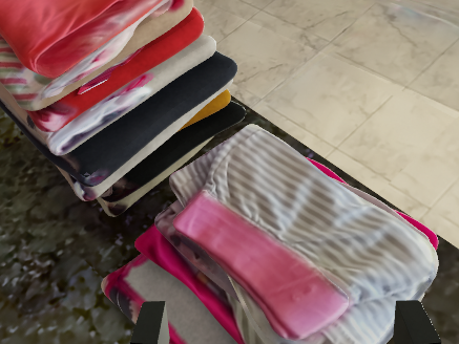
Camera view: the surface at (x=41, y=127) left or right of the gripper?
Left for the surface at (x=41, y=127).

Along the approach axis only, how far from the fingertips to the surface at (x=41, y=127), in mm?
About 285 mm.

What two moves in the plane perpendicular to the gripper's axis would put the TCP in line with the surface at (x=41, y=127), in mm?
The alignment correction needed for the surface at (x=41, y=127) in the end effector's frame is 175 mm to the left and 40 mm down.

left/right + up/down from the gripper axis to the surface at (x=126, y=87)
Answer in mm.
Move 113 mm to the left and 20 mm down.

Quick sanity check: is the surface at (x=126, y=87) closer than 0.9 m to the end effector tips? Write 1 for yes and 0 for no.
1

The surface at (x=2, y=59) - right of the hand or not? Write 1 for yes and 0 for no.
0

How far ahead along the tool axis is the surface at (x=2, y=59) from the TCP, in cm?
Something like 30.8 cm.

